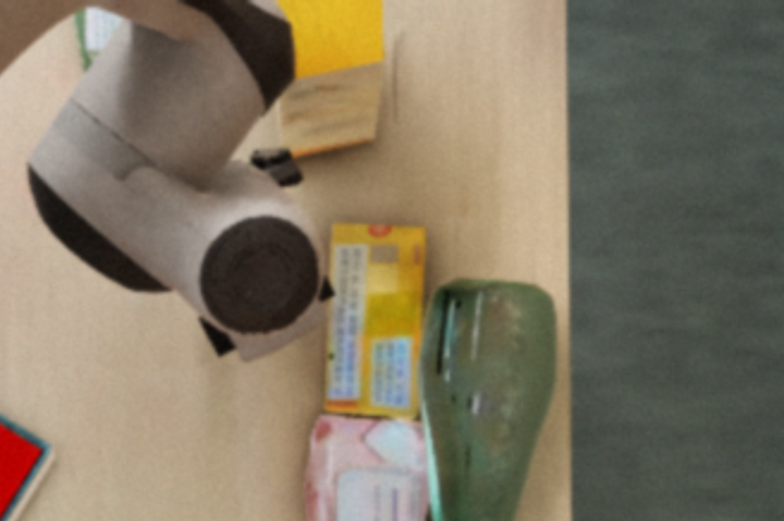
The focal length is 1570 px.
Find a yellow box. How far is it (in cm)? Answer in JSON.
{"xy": [381, 357], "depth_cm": 121.1}
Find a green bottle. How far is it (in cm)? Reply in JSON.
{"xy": [472, 345], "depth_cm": 113.1}
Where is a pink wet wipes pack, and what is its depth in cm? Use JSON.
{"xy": [352, 500], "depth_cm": 118.6}
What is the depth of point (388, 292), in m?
1.215
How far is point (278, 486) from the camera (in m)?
1.230
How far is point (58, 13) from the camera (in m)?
0.740
